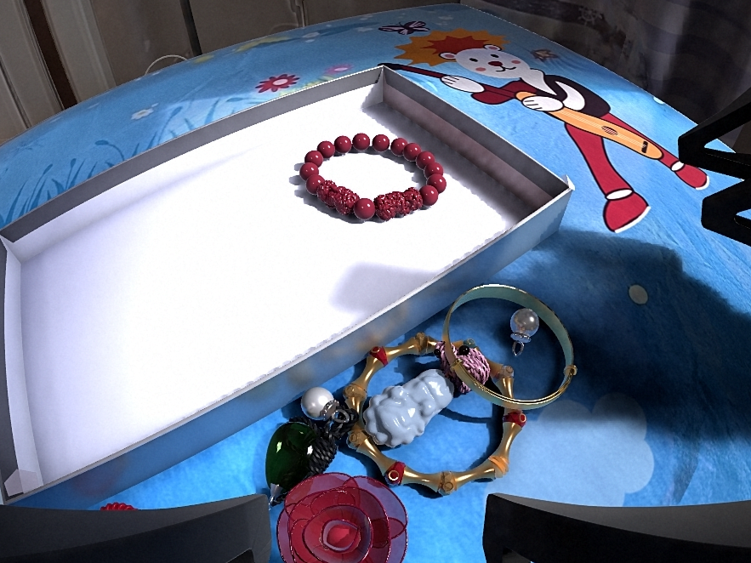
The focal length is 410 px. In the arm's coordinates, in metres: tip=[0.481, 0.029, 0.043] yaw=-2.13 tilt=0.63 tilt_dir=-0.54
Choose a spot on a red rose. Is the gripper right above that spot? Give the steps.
Red rose: at (316, 540)
Spot straight below the gripper: (377, 533)
Error right in the image ≈ -0.021 m
Error up in the image ≈ -0.004 m
Image right, in the arm's axes = (cos(yaw), sin(yaw)) = (cos(-2.13), sin(-2.13)) = (-0.531, -0.848)
Image up, in the arm's axes = (-sin(yaw), cos(yaw)) = (0.848, -0.531)
Move = error right × image right + error up × image up = -0.021 × (-0.531, -0.848) + (-0.004) × (0.848, -0.531) = (0.008, 0.020) m
Target = tip + move = (0.481, 0.029) + (0.008, 0.020) = (0.489, 0.049) m
Length of the move = √(0.008² + 0.020²) = 0.022 m
Lined up (within 0.02 m)? 0.022 ≥ 0.02, so no
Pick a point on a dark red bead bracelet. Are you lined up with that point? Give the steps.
Dark red bead bracelet: at (405, 206)
Spot straight below the gripper: (377, 533)
Error right in the image ≈ 0.016 m
Error up in the image ≈ 0.160 m
Image right, in the arm's axes = (cos(yaw), sin(yaw)) = (cos(-2.13), sin(-2.13)) = (-0.531, -0.848)
Image up, in the arm's axes = (-sin(yaw), cos(yaw)) = (0.848, -0.531)
Move = error right × image right + error up × image up = 0.016 × (-0.531, -0.848) + 0.160 × (0.848, -0.531) = (0.127, -0.099) m
Target = tip + move = (0.481, 0.029) + (0.127, -0.099) = (0.608, -0.070) m
Length of the move = √(0.127² + (-0.099)²) = 0.161 m
Lined up (within 0.02 m)? 0.161 ≥ 0.02, so no
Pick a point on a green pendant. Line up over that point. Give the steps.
Green pendant: at (297, 463)
Spot straight below the gripper: (377, 533)
Error right in the image ≈ -0.030 m
Error up in the image ≈ 0.025 m
Image right, in the arm's axes = (cos(yaw), sin(yaw)) = (cos(-2.13), sin(-2.13)) = (-0.531, -0.848)
Image up, in the arm's axes = (-sin(yaw), cos(yaw)) = (0.848, -0.531)
Move = error right × image right + error up × image up = -0.030 × (-0.531, -0.848) + 0.025 × (0.848, -0.531) = (0.037, 0.012) m
Target = tip + move = (0.481, 0.029) + (0.037, 0.012) = (0.518, 0.041) m
Length of the move = √(0.037² + 0.012²) = 0.039 m
Lined up to begin with (within 0.02 m)? 0.039 ≥ 0.02, so no
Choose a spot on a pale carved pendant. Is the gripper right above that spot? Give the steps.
Pale carved pendant: at (407, 422)
Spot straight below the gripper: (377, 533)
Error right in the image ≈ 0.011 m
Error up in the image ≈ 0.041 m
Image right, in the arm's axes = (cos(yaw), sin(yaw)) = (cos(-2.13), sin(-2.13)) = (-0.531, -0.848)
Image up, in the arm's axes = (-sin(yaw), cos(yaw)) = (0.848, -0.531)
Move = error right × image right + error up × image up = 0.011 × (-0.531, -0.848) + 0.041 × (0.848, -0.531) = (0.029, -0.031) m
Target = tip + move = (0.481, 0.029) + (0.029, -0.031) = (0.510, -0.002) m
Length of the move = √(0.029² + (-0.031)²) = 0.042 m
Lined up (within 0.02 m)? 0.042 ≥ 0.02, so no
